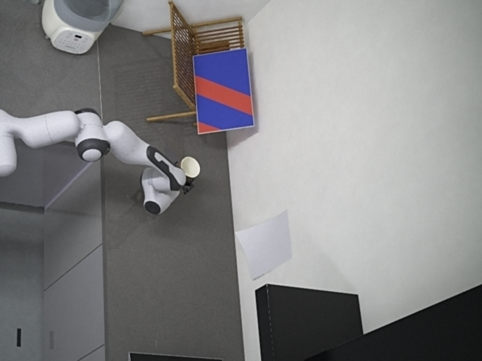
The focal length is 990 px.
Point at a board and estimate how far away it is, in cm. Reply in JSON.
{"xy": [228, 109], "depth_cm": 424.1}
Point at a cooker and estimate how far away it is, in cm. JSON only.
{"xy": [83, 40], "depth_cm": 416.8}
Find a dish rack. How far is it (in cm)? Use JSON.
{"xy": [217, 44], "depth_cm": 456.4}
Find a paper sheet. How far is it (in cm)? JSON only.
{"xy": [268, 247], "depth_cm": 404.4}
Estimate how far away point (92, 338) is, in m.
3.99
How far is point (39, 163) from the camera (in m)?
4.29
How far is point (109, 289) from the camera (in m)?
3.90
